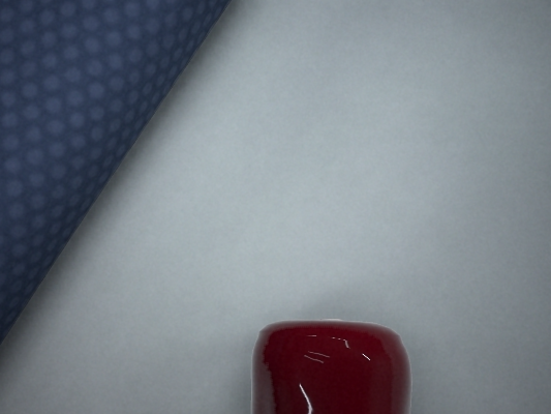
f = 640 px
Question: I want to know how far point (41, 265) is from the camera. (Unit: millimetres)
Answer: 173 millimeters

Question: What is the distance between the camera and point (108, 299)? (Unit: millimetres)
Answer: 183 millimeters

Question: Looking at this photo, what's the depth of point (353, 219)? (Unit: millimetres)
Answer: 181 millimeters

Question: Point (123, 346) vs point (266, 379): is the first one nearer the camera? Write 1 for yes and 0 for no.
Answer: 0

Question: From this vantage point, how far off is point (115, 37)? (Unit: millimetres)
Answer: 162 millimeters

